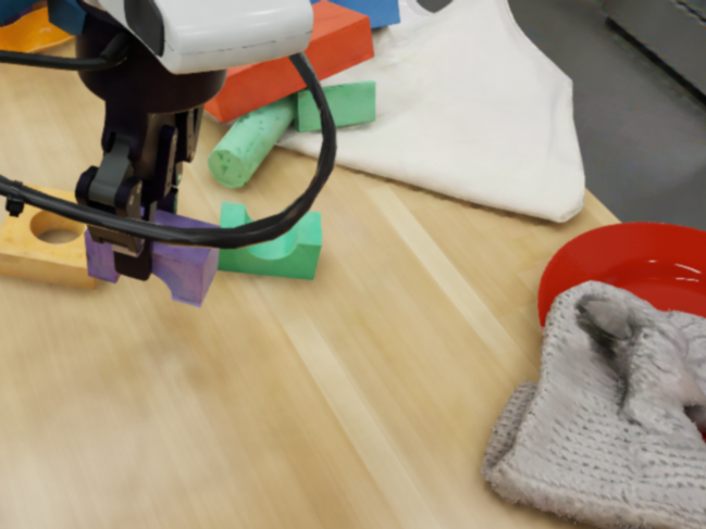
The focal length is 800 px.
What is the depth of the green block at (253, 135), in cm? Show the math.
Real size: about 3.6 cm
Edge pixels: (235, 122), (270, 148)
Size in pixels = sqrt((270 - 235)^2 + (148 - 122)^2) = 44 px
Depth = focal length * real size / size in pixels = 800 * 3.6 / 44 = 65.5 cm
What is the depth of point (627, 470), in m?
0.47
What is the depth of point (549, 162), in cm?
68.8
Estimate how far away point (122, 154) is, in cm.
38.9
